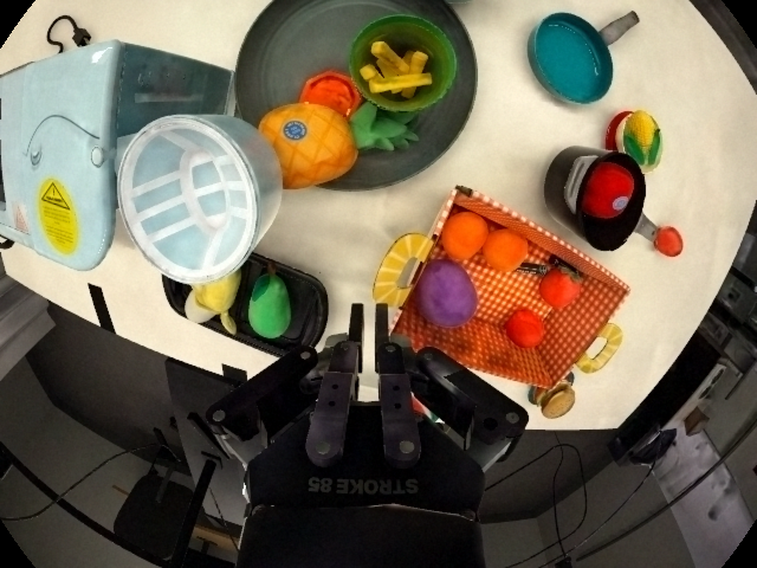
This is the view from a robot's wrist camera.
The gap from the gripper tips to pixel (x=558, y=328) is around 32.9cm.
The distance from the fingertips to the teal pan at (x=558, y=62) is 36.4cm.
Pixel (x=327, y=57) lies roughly 28.0cm from the fingertips.
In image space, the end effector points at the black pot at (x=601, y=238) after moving up.
